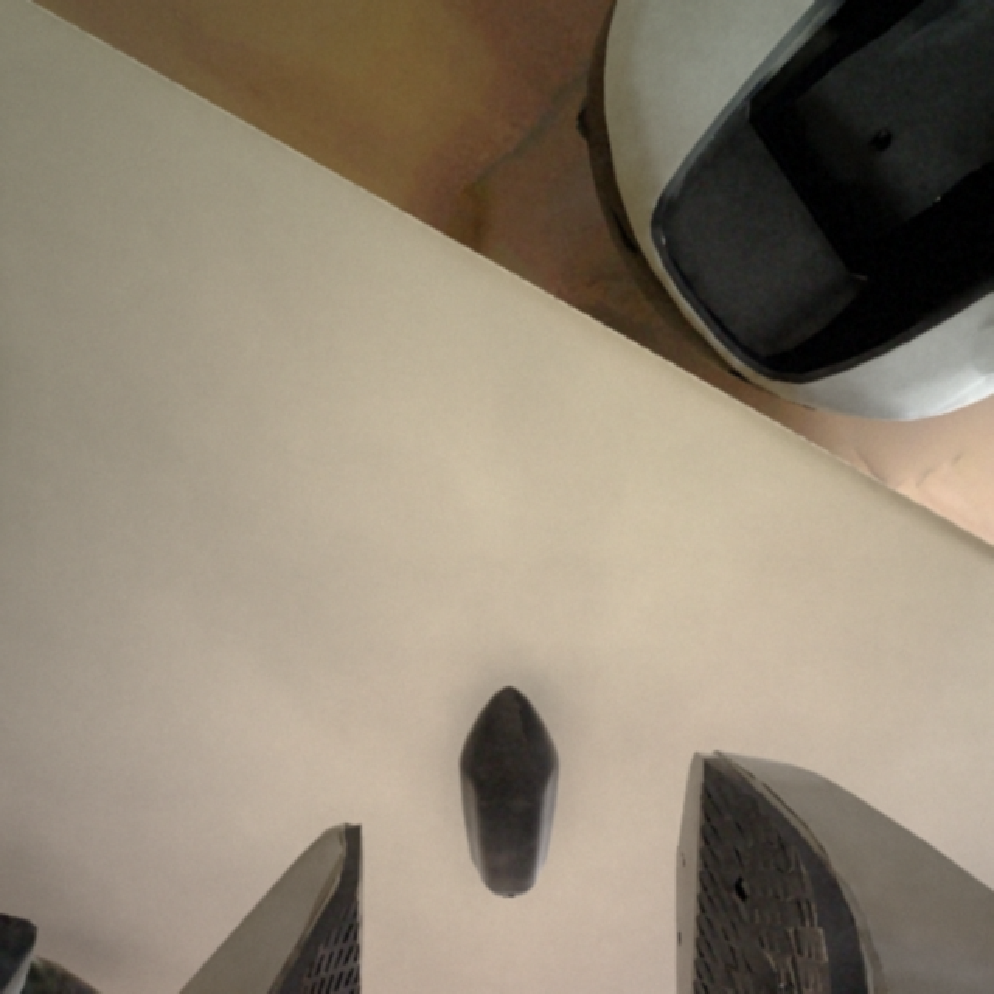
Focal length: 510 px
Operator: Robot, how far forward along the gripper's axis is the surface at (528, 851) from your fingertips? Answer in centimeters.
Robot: 1.1 centimeters.
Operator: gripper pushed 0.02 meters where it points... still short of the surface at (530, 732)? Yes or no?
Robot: No.
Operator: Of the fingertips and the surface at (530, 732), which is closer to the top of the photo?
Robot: The surface at (530, 732).
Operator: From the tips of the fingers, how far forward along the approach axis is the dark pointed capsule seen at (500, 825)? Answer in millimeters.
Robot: 8 millimeters.
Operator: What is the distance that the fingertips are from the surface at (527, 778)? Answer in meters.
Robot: 0.009 meters.
